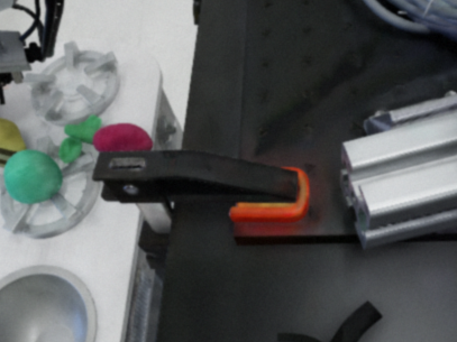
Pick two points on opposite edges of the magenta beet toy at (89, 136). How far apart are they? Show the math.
Real size ~ 10.5 cm
Endpoints: (61, 142), (142, 128)
Size in the image = sqrt((142 - 61)**2 + (142 - 128)**2) = 82 px
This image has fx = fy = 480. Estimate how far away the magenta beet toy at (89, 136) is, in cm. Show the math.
Depth = focal length * real size / size in the image = 480 * 10.5 / 82 = 61.5 cm
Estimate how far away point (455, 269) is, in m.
0.227
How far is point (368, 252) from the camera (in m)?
0.239
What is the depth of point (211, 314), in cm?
24.0
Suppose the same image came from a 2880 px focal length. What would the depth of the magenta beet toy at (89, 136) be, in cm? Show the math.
Depth = focal length * real size / size in the image = 2880 * 10.5 / 82 = 368.8 cm
